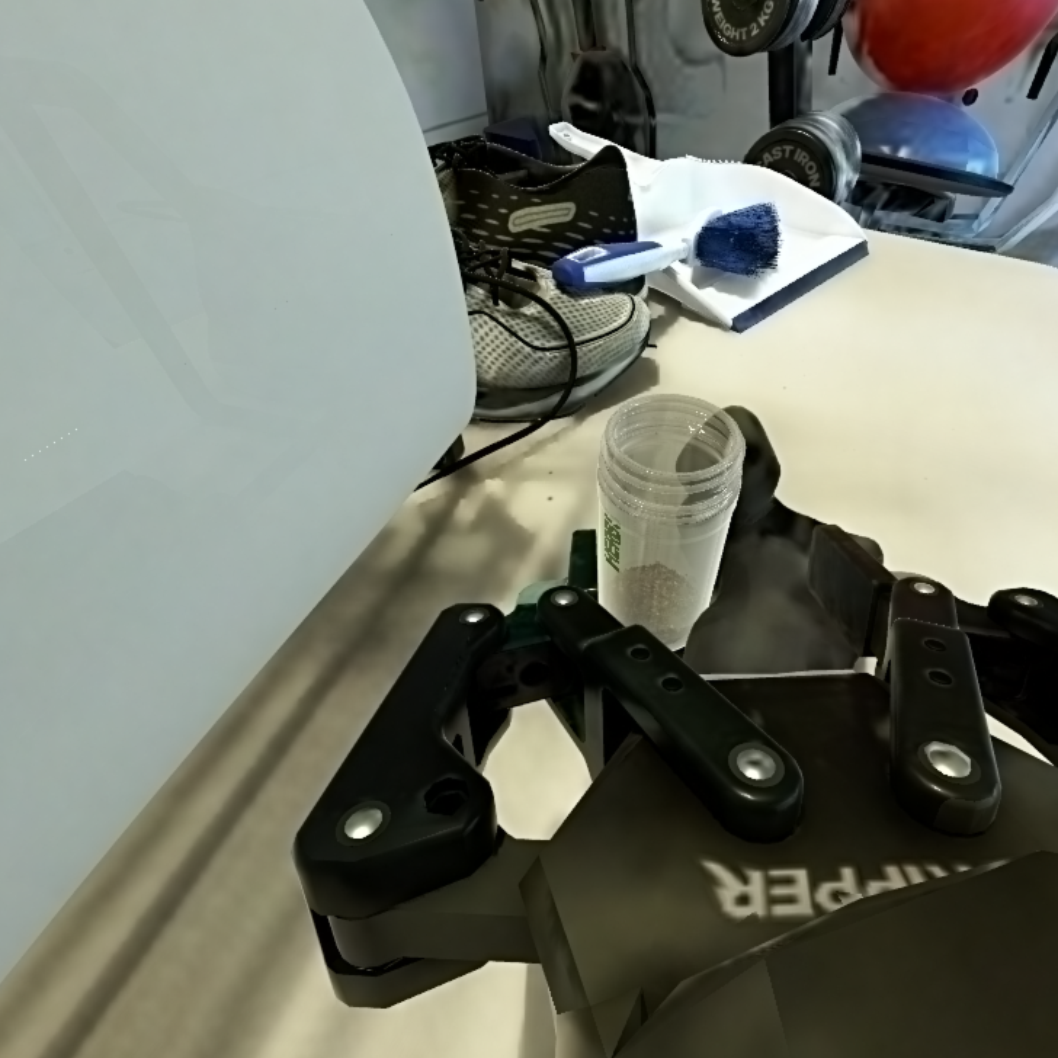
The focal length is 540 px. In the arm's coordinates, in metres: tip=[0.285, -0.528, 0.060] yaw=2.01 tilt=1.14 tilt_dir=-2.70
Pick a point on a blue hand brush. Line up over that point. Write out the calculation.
Blue hand brush: pixel (740, 236)
Going straight down, the gripper lands at: (676, 662)
Gap right in the picture ≈ 0.082 m
Gap up in the picture ≈ 0.330 m
Picture right, in the arm's axes = (cos(yaw), sin(yaw)) = (cos(2.01), sin(2.01)) = (-0.425, 0.905)
Picture up, in the arm's axes = (-sin(yaw), cos(yaw)) = (-0.905, -0.425)
Move = gap right · picture right + gap up · picture up = 0.082 · (-0.425, 0.905) + 0.330 · (-0.905, -0.425) = (-0.334, -0.066) m
New position = tip + move = (0.285, -0.528) + (-0.334, -0.066) = (-0.049, -0.594) m
Length of the move = √((-0.334)² + (-0.066)²) = 0.340 m
Already lined up (within 0.02 m)? 0.340 ≥ 0.02, so no
